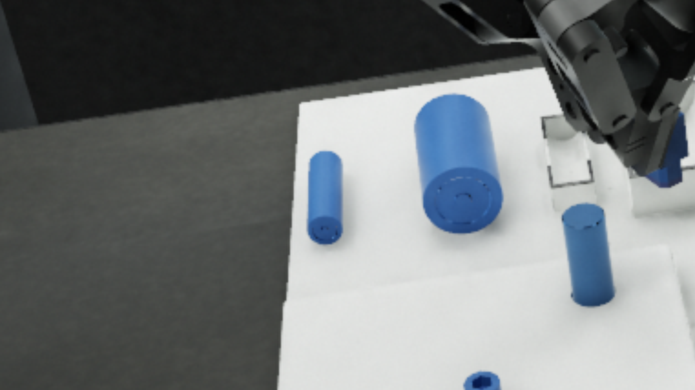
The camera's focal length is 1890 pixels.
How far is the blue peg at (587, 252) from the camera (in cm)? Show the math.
Actual size: about 3.9 cm
Opposite edges: (581, 204), (595, 305)
Size in the image = sqrt((595 - 581)^2 + (305 - 204)^2) = 102 px
Depth = focal length * actual size / size in the image = 1890 * 3.9 / 102 = 72.3 cm
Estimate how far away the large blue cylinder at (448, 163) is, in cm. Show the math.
Actual size: about 3.3 cm
Opposite edges: (417, 167), (497, 159)
Size in the image = sqrt((497 - 417)^2 + (167 - 159)^2) = 80 px
Depth = focal length * actual size / size in the image = 1890 * 3.3 / 80 = 78.0 cm
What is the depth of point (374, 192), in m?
0.810
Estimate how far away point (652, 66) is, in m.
0.553
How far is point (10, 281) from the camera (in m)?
0.798
